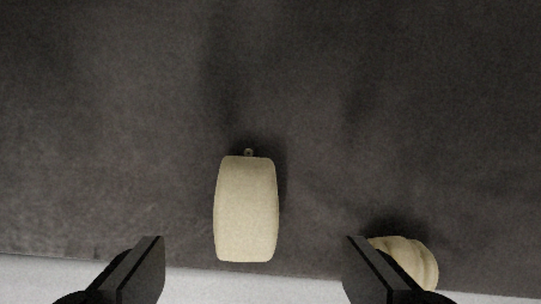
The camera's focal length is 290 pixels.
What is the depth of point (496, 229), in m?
0.202
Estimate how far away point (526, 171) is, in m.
0.198
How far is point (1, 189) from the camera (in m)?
0.196
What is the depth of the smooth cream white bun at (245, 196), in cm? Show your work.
Actual size ≈ 6.5 cm
Opposite edges: (245, 149), (245, 261)
Size in pixels = 261 - 149 = 112 px
Depth = focal length · actual size / size in pixels = 290 · 6.5 / 112 = 16.8 cm
